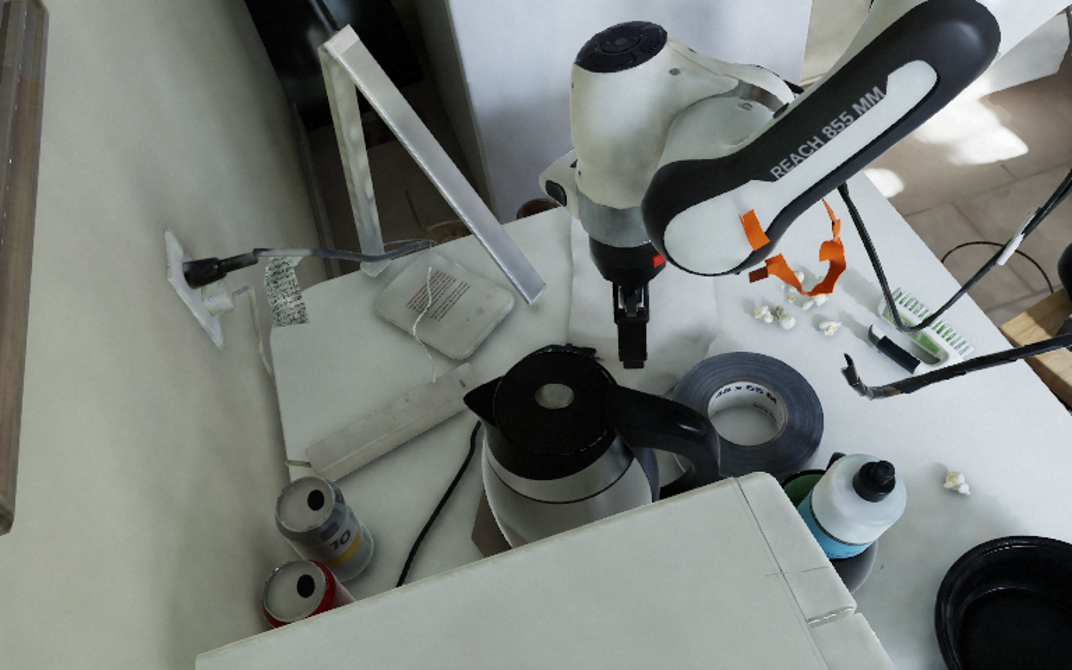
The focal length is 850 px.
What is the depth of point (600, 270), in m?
0.800
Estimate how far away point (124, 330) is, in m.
0.645
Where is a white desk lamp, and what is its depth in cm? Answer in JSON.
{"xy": [369, 77], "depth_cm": 78.2}
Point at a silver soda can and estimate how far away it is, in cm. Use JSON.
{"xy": [331, 539], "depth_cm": 79.1}
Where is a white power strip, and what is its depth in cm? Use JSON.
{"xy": [366, 434], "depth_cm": 93.0}
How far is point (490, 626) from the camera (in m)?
0.507
